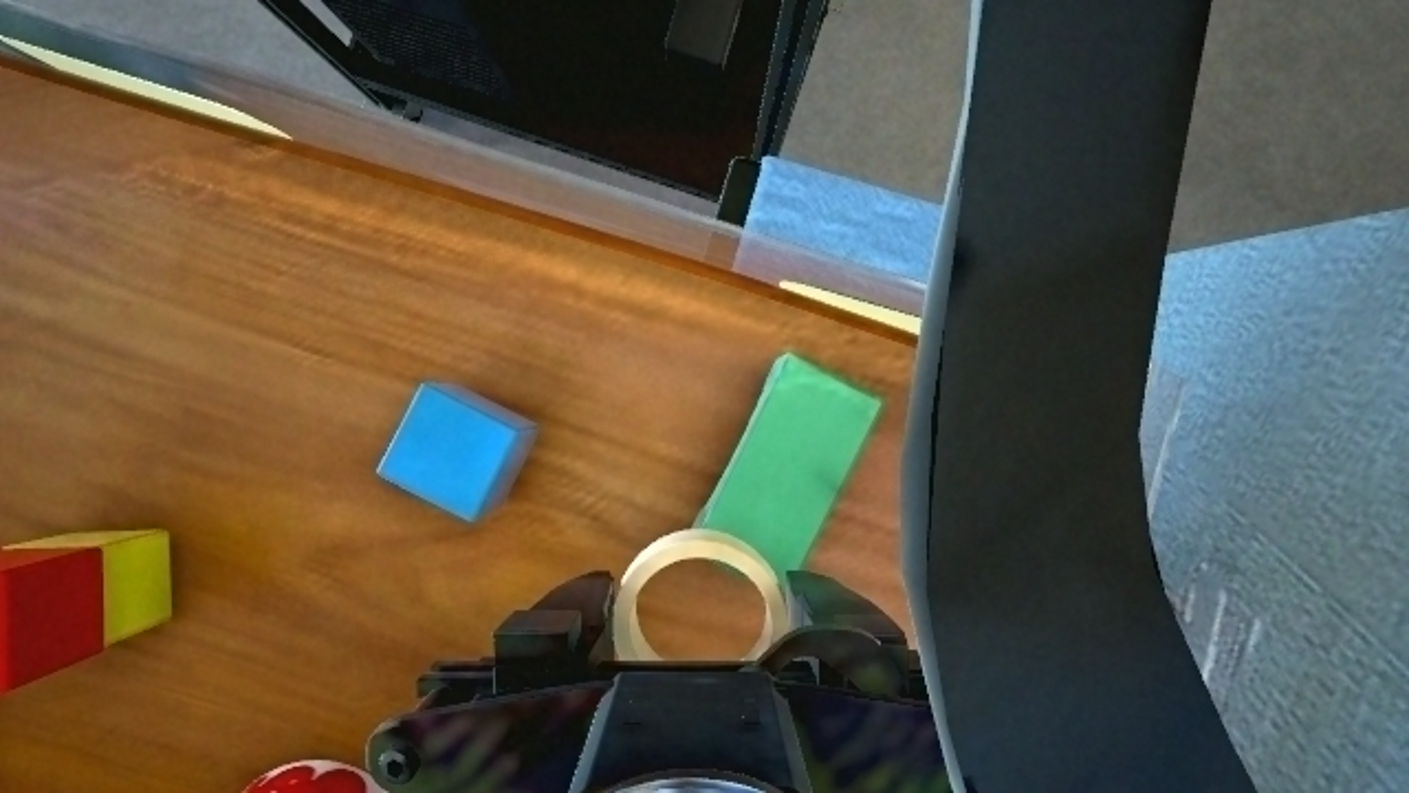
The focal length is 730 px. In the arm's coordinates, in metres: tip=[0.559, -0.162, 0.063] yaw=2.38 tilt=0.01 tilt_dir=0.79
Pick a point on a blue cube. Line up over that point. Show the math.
Blue cube: at (463, 437)
Going straight down, the gripper lands at: (701, 573)
Error right in the image: about -0.065 m
Error up in the image: about 0.045 m
Image right, in the arm's axes = (cos(yaw), sin(yaw)) = (cos(2.38), sin(2.38)) = (-0.724, 0.690)
Image up, in the arm's axes = (-sin(yaw), cos(yaw)) = (-0.690, -0.724)
Move = error right * image right + error up * image up = -0.065 * (-0.724, 0.690) + 0.045 * (-0.690, -0.724) = (0.016, -0.077) m
Goal = tip + move = (0.559, -0.162) + (0.016, -0.077) = (0.575, -0.239) m
Length of the move = sqrt(0.016^2 + (-0.077)^2) = 0.079 m
Already lined up (within 0.02 m)? 0.079 >= 0.02, so no
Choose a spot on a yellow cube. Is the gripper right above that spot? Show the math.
Yellow cube: at (130, 595)
Going straight down, the gripper lands at: (701, 573)
Error right in the image: about -0.166 m
Error up in the image: about -0.003 m
Image right, in the arm's axes = (cos(yaw), sin(yaw)) = (cos(2.38), sin(2.38)) = (-0.724, 0.690)
Image up, in the arm's axes = (-sin(yaw), cos(yaw)) = (-0.690, -0.724)
Move = error right * image right + error up * image up = -0.166 * (-0.724, 0.690) + (-0.003) * (-0.690, -0.724) = (0.122, -0.112) m
Goal = tip + move = (0.559, -0.162) + (0.122, -0.112) = (0.681, -0.274) m
Length of the move = sqrt(0.122^2 + (-0.112)^2) = 0.166 m
Lined up (within 0.02 m)? 0.166 >= 0.02, so no
